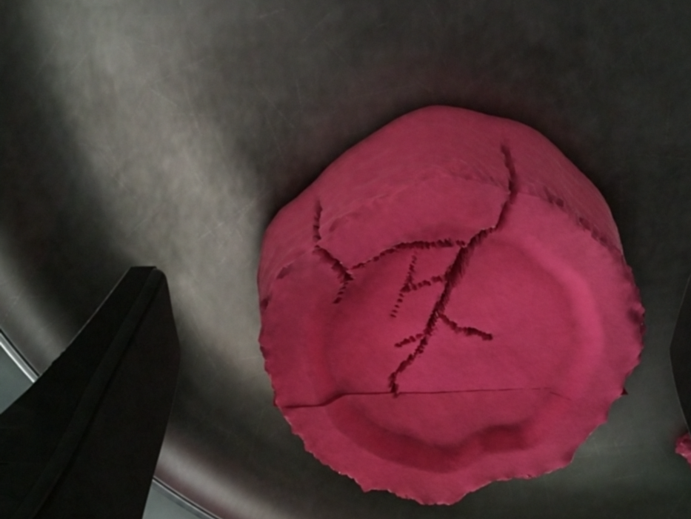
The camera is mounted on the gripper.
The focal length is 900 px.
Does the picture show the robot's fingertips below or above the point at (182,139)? The robot's fingertips appear below the point at (182,139) in the picture.
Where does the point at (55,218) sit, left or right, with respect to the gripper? Aligning the TCP with the point at (55,218) requires a shift to the left.
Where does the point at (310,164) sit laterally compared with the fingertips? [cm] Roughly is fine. The side-to-side move that centers the gripper on the point at (310,164) is 2 centimeters left.
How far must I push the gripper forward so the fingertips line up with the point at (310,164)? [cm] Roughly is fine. Counting only the direction the gripper points, the point at (310,164) is ahead of the jaw tips by 2 centimeters.
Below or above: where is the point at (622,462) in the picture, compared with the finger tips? The point at (622,462) appears below the finger tips in the picture.
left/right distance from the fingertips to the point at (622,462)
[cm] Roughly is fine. Centering the tool tip on the point at (622,462) calls for a sideways translation of 5 centimeters right.
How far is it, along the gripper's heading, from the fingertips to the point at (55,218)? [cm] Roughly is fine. The along-axis distance from the fingertips to the point at (55,218) works out to 2 centimeters.
